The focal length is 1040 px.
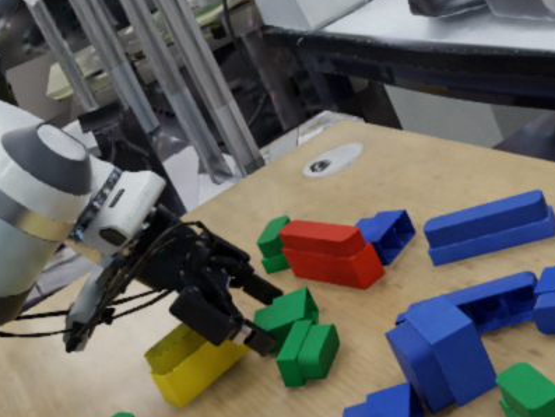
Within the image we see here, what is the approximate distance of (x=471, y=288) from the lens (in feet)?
2.99

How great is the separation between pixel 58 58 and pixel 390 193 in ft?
5.92

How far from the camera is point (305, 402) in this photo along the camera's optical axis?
0.92 meters

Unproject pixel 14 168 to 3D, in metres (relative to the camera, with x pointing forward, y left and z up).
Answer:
(0.856, 0.214, 0.032)

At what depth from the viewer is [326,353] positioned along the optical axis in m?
0.95

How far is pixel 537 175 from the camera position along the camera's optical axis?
1.12 metres

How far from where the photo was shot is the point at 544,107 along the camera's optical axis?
1.35m

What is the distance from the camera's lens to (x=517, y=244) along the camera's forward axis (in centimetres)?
100.0

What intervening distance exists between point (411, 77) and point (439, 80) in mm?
93

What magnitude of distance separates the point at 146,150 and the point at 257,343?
69.6 cm

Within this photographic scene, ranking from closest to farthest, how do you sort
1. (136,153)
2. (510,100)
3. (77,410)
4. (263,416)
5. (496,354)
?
(496,354) → (263,416) → (77,410) → (510,100) → (136,153)

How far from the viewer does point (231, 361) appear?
104.6cm

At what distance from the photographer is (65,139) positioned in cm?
91.7

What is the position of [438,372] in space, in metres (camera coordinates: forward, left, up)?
(0.801, -0.125, -0.128)

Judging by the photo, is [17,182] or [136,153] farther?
[136,153]

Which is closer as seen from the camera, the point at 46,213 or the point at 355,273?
the point at 46,213

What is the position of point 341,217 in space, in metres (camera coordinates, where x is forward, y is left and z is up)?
(1.258, -0.078, -0.011)

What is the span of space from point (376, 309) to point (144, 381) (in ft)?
0.88

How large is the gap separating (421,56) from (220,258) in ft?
2.00

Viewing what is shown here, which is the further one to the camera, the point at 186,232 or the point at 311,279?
the point at 311,279

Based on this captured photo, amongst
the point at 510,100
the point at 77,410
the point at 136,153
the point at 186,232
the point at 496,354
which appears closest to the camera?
the point at 496,354

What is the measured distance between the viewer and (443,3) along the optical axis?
1482 millimetres

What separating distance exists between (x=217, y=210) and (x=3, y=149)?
0.63 m
